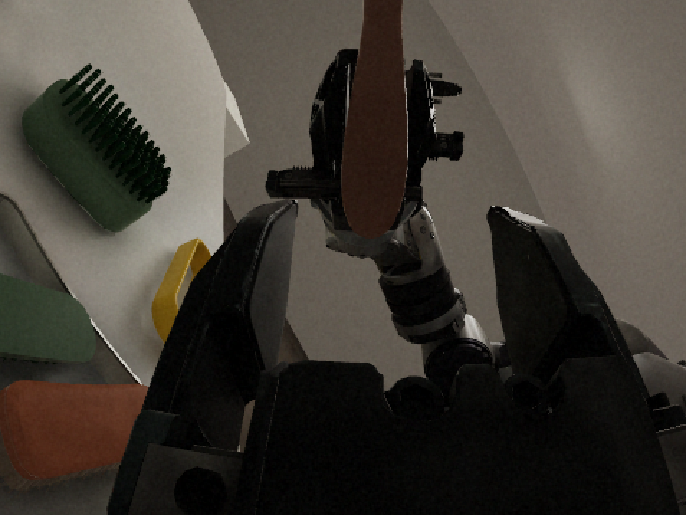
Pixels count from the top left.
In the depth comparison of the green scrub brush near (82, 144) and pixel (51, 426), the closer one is pixel (51, 426).
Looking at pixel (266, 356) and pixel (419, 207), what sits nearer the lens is pixel (266, 356).
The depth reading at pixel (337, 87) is 0.126 meters.
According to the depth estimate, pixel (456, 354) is 0.325 meters from the camera.
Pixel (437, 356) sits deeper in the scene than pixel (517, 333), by 0.252 meters.
